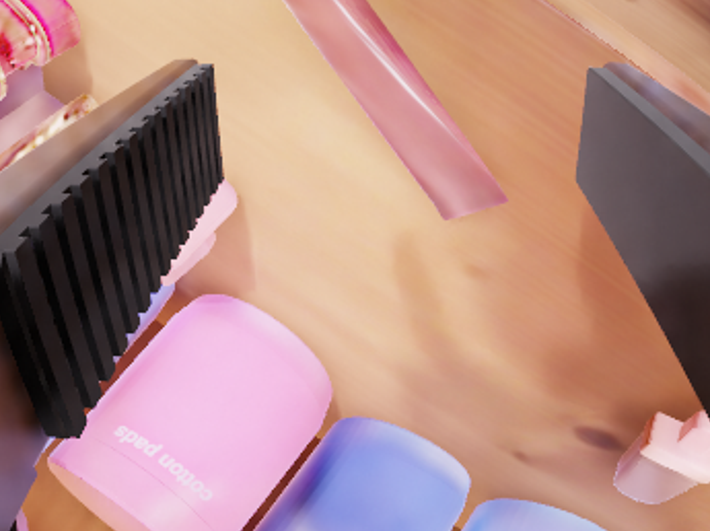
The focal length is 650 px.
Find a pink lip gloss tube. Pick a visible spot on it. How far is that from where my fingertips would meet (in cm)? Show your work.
Where the fingertips would meet: at (400, 109), depth ≈ 10.9 cm
Pink lip gloss tube: at (328, 13), depth ≈ 16.8 cm
Forward = object depth − fingertip depth = 16.8 − 10.9 = 5.9 cm
Right of the fingertips ≈ -1.8 cm
Down from the fingertips ≈ -3.8 cm
Total distance = √(forward² + right² + down²) = √(5.9² + (-1.8)² + (-3.8)²) = 7.2 cm
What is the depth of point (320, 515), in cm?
29.2
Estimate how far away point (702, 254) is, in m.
0.059
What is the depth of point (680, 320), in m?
0.064
